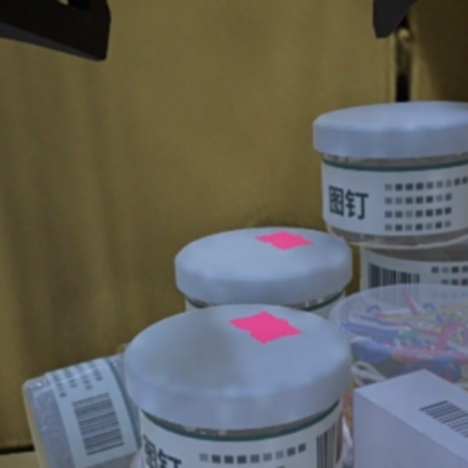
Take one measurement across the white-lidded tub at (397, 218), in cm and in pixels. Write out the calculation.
Physical size ≈ 2.8 cm
Opposite edges: (405, 158), (408, 248)
Apparent size = sqrt((408 - 405)^2 + (248 - 158)^2) = 90 px
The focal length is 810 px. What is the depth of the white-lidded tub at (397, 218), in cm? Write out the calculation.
Distance from the camera = focal length * physical size / apparent size = 810 * 2.8 / 90 = 25.2 cm
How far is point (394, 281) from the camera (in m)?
0.267
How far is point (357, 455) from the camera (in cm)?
19.0
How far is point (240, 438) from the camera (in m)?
0.188
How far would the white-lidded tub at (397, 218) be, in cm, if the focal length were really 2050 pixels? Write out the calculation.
Distance from the camera = focal length * physical size / apparent size = 2050 * 2.8 / 90 = 63.8 cm
